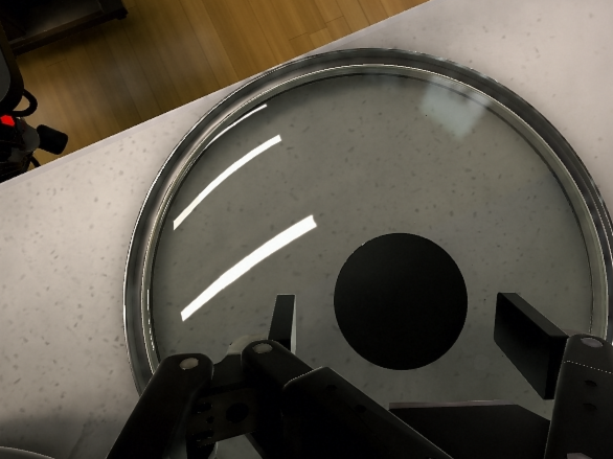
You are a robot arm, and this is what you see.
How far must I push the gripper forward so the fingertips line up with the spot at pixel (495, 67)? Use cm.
Around 10.8cm.

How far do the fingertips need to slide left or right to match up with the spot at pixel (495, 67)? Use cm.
8.4cm right.

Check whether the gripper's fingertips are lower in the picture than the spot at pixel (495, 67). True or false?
True.

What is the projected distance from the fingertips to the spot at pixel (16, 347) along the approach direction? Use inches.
Around 2.3in.

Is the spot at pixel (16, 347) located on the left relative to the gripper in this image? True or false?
True.

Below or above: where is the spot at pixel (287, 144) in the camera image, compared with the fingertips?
Above.

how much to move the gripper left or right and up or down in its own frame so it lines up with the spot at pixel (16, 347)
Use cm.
19.6cm left and 4.8cm down.

